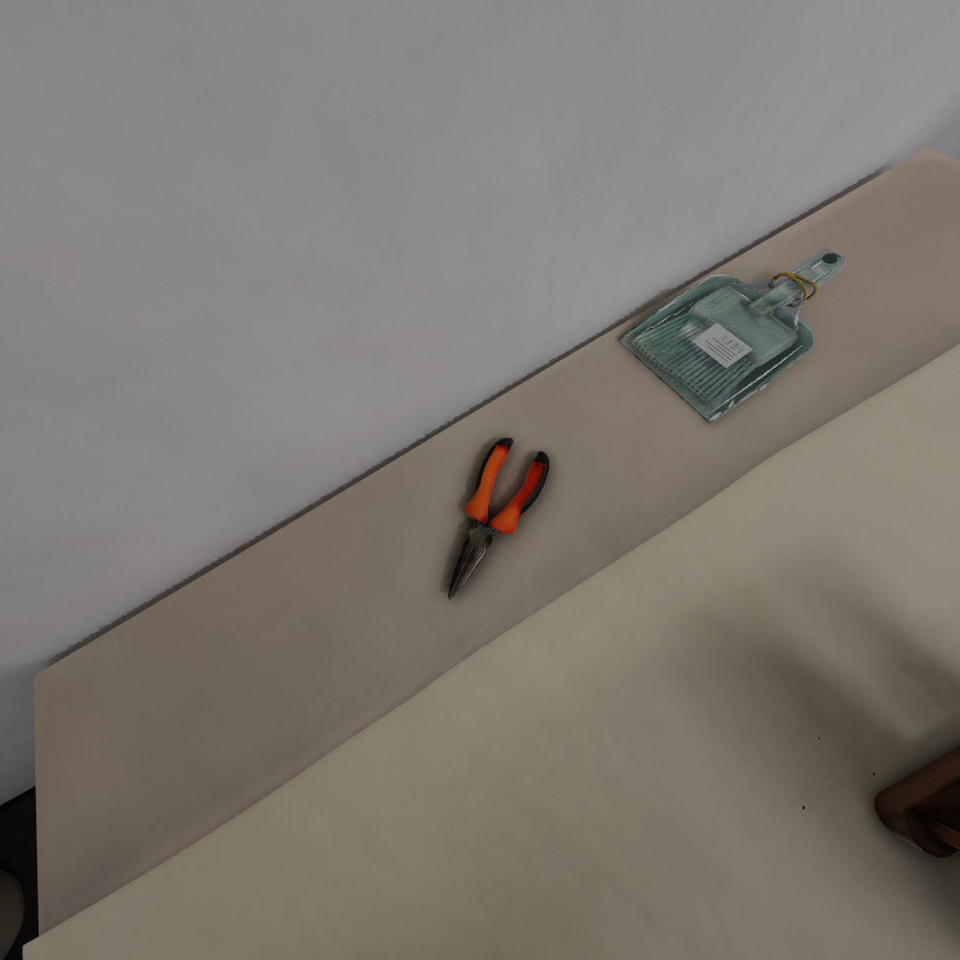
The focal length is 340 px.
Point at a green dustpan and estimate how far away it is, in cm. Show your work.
Pixel: (723, 358)
Opposite edges: (715, 275), (780, 373)
Size in the image = √((780 - 715)² + (373 - 275)²) = 118 px
Real size ≈ 12.3 cm
Depth = focal length × real size / size in the image = 340 × 12.3 / 118 = 35.4 cm
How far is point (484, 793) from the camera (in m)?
0.253
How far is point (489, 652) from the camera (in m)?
0.285
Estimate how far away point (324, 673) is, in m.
0.298
